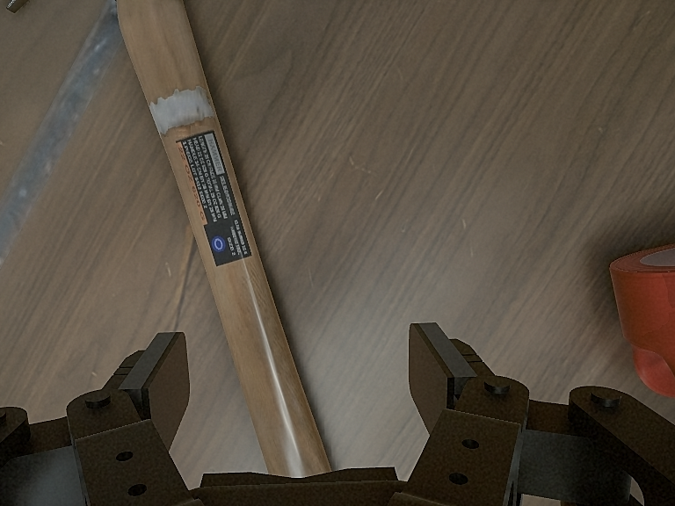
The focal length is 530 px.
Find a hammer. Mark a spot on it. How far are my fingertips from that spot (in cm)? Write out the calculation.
Where the fingertips would meet: at (297, 360), depth ~ 15.2 cm
Hammer: at (274, 412), depth ~ 30.4 cm
Ahead = object depth - fingertip depth = 30.4 - 15.2 = 15.2 cm
Right of the fingertips ~ -1.3 cm
Down from the fingertips ~ 6.1 cm
Total distance = sqrt(ahead**2 + right**2 + down**2) = sqrt(15.2**2 + (-1.3)**2 + 6.1**2) = 16.4 cm
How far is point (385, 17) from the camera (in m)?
0.31
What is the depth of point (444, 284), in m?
0.32
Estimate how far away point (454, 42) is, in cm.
31.1
